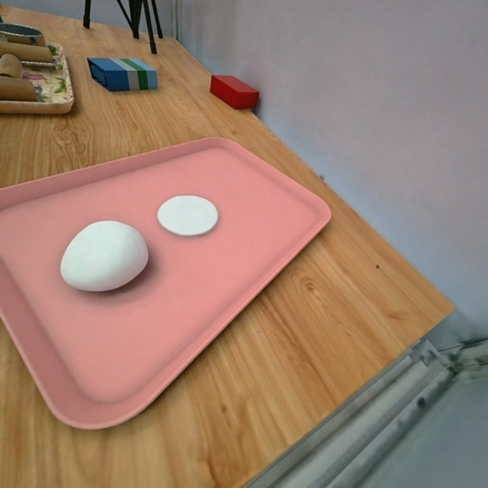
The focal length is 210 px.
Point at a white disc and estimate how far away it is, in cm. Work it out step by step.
Position in the image: (185, 210)
Edges: (157, 216), (218, 216)
Size in pixels = 218 - 157 = 61 px
Real size ~ 6.3 cm
Distance = focal length * real size / size in pixels = 210 * 6.3 / 61 = 21.7 cm
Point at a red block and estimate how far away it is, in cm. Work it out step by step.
Position in the image: (239, 89)
Edges: (210, 78), (256, 106)
Size in pixels = sqrt((256 - 210)**2 + (106 - 78)**2) = 54 px
Real size ~ 11.8 cm
Distance = focal length * real size / size in pixels = 210 * 11.8 / 54 = 45.9 cm
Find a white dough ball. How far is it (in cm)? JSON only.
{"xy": [100, 265], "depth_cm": 14.4}
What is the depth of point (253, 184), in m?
0.295
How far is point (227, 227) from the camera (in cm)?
23.2
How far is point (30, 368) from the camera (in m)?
0.116
